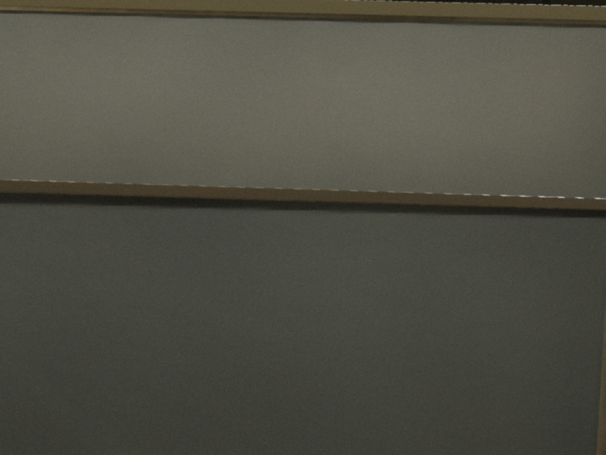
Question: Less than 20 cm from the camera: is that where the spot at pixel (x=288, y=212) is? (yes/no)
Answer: no

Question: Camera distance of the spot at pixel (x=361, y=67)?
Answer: 49.2 cm

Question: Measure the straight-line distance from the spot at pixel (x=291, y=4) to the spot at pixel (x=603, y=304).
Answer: 31.5 cm

